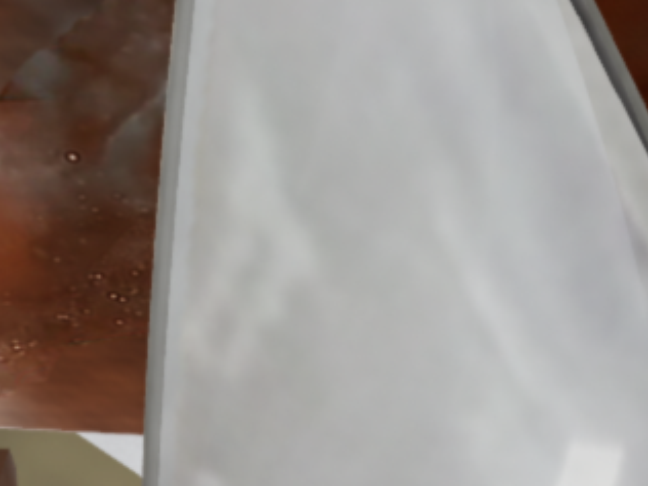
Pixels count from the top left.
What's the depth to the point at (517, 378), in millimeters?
The camera is 128 millimeters from the point at (517, 378).

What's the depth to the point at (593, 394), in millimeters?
The camera is 128 millimeters from the point at (593, 394).

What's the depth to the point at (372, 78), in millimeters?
The camera is 119 millimeters from the point at (372, 78).

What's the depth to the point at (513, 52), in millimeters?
The camera is 115 millimeters from the point at (513, 52).

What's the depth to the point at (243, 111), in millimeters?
The camera is 126 millimeters from the point at (243, 111).

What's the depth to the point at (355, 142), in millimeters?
The camera is 122 millimeters from the point at (355, 142).

